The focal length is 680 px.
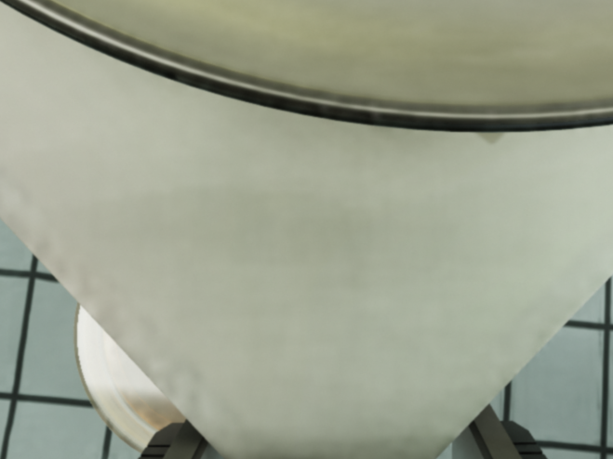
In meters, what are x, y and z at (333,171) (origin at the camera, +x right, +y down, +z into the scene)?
(0.005, -0.011, 0.131)

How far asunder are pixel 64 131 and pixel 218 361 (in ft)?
0.175

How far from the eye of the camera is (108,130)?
0.134 metres

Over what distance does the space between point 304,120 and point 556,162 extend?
50mm

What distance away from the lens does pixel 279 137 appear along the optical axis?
13.2cm

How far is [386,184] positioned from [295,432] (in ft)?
0.160

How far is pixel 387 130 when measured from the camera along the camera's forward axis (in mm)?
131

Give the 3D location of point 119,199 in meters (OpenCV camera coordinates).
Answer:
(-0.035, -0.006, 0.132)

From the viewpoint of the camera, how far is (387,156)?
13.0 cm

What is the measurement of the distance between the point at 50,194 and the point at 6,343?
16.6cm

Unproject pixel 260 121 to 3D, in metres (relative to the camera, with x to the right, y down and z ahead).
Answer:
(-0.009, -0.021, 0.132)

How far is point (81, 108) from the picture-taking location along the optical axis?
0.135 meters

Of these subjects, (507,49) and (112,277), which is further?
(112,277)

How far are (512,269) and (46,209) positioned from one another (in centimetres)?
8.9

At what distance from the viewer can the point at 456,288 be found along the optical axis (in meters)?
0.128

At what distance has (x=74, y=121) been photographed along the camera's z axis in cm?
13.4

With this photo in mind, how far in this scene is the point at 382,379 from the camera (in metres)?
0.127

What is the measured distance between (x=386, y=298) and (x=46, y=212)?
2.61 inches

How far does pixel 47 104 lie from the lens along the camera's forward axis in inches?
5.31

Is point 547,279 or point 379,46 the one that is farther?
point 547,279
